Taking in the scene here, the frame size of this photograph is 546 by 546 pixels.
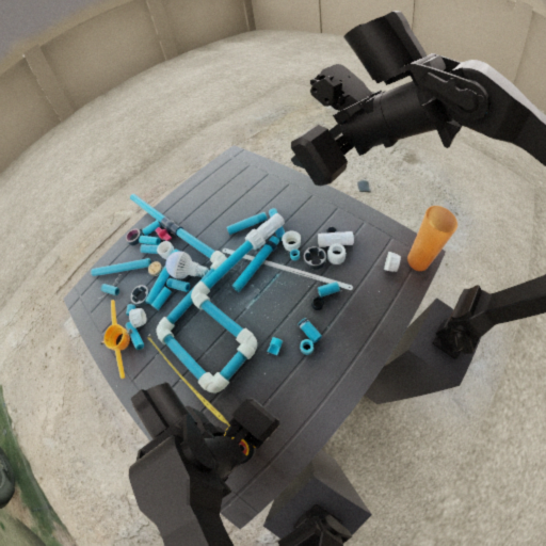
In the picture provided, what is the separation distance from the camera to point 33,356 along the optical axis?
1.292 meters

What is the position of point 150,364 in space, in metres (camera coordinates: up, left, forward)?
(-0.195, 0.262, 0.523)

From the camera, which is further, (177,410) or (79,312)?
(79,312)

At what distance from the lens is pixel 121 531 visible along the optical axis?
76.2cm

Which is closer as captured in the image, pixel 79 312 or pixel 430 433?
pixel 79 312

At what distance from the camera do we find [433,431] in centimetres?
94.3

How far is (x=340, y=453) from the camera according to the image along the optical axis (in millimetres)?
958

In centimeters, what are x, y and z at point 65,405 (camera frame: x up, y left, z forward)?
(-76.4, 119.4, 112.2)

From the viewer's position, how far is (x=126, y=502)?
854 mm

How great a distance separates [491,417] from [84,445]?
2.100m

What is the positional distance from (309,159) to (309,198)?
435mm

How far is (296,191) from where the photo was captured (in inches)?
28.14

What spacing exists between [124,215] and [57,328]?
978 millimetres

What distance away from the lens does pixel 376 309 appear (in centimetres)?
52.7

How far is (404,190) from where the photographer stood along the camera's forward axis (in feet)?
5.611

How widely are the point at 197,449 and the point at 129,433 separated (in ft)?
4.050

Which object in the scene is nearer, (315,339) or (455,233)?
(315,339)
